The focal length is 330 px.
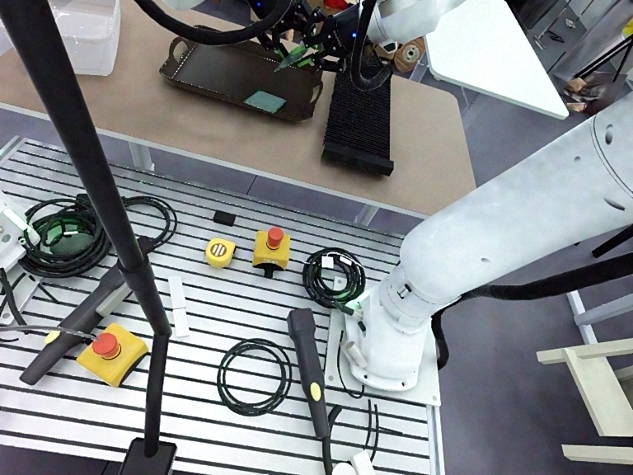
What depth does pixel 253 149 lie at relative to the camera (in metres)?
0.79

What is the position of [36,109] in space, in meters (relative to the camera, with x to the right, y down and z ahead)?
(-0.588, -0.269, 0.697)

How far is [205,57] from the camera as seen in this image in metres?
0.93

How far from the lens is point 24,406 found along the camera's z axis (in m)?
0.53

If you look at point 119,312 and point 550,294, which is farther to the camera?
point 119,312

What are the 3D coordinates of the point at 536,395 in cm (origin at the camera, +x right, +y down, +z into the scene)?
(107.2, 77.0, 161.7)

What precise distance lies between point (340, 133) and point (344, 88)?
0.20m

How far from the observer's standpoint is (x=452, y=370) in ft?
5.17

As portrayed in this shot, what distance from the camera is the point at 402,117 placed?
3.347ft

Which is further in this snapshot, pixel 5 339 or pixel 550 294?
pixel 5 339

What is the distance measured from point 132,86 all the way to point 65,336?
0.59 m

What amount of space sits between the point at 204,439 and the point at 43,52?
0.61 m

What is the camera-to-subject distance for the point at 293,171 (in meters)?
0.78

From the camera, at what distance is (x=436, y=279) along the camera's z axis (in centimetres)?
40.3

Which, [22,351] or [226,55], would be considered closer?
[22,351]

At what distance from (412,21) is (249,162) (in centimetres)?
42.7

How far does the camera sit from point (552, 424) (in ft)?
5.11

